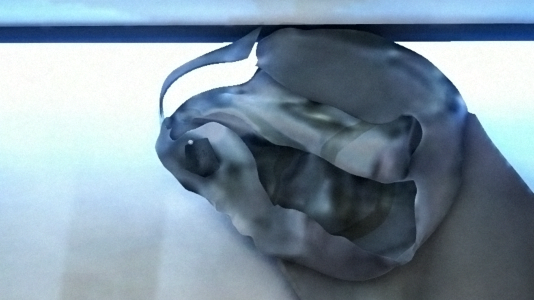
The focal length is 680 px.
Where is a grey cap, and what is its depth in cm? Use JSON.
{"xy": [381, 210], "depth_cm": 48.4}
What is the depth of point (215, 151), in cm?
47.7
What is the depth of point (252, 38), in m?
0.484
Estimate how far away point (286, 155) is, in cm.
50.9
